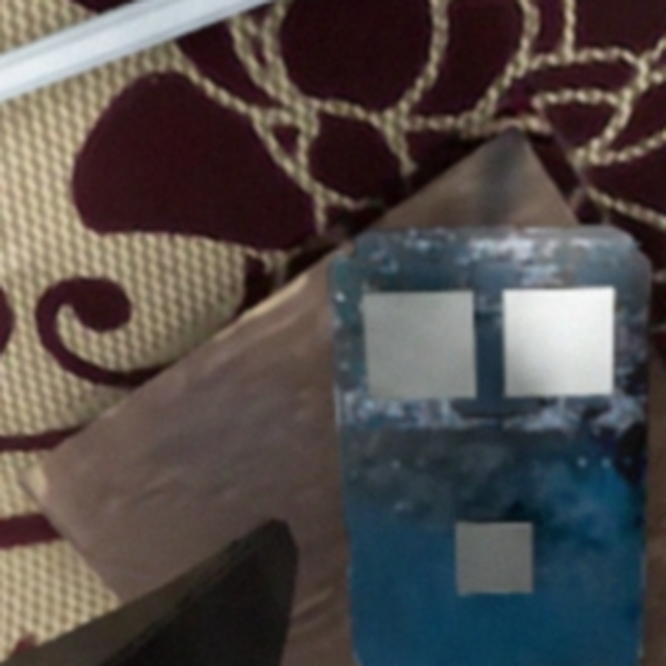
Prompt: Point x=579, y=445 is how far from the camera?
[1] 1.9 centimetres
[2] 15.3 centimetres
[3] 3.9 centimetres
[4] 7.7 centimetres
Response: [2]

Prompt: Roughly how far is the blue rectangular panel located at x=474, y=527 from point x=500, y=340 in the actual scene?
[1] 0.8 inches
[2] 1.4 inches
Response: [2]

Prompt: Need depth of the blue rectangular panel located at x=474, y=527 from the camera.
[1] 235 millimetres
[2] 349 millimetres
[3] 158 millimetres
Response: [3]

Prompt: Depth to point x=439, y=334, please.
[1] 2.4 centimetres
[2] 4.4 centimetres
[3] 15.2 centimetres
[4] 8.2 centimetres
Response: [3]

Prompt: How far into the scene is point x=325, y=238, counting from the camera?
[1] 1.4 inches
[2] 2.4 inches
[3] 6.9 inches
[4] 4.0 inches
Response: [3]

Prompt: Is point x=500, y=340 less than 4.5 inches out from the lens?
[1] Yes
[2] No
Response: [2]

